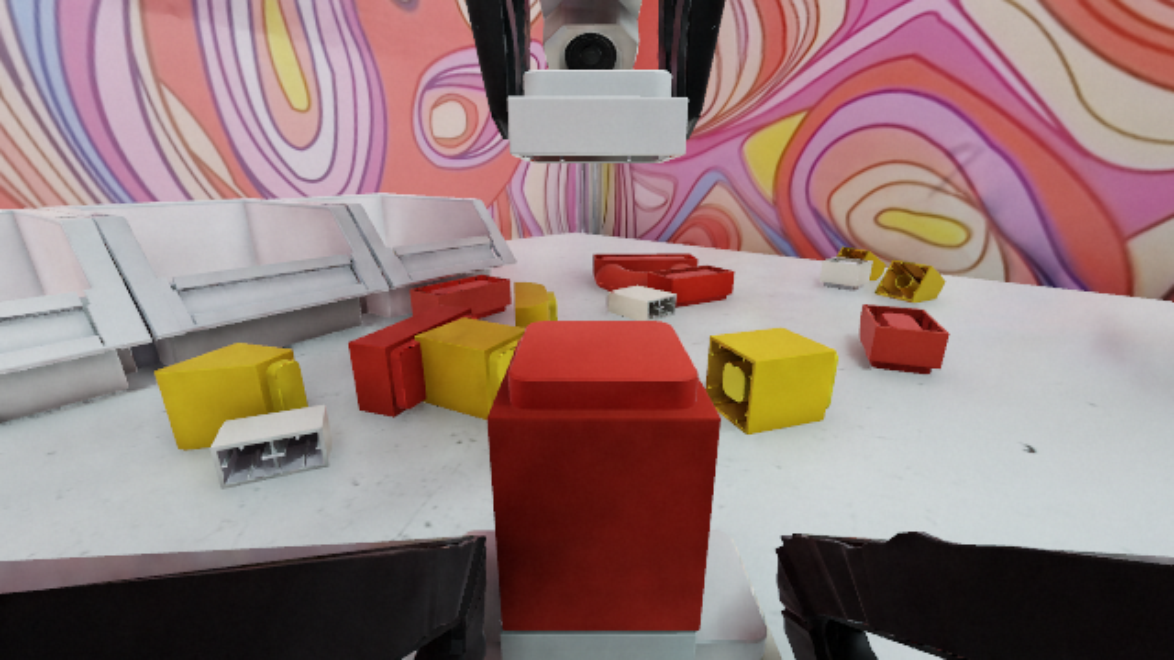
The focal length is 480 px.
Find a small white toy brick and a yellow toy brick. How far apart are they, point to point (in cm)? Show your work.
Small white toy brick: pixel (277, 433), depth ≈ 16.0 cm
Yellow toy brick: pixel (776, 389), depth ≈ 18.6 cm
Difference in the image plane ≈ 17.8 cm
Depth difference = 18.6 − 16.0 = 2.6 cm
Distance = √(difference in the image plane² + depth difference²) = √(17.8² + 2.6²) = 18.0 cm
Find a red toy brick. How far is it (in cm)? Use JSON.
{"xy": [376, 376], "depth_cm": 19.8}
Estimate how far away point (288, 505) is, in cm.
14.9
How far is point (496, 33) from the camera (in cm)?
8.9
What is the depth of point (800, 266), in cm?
53.0
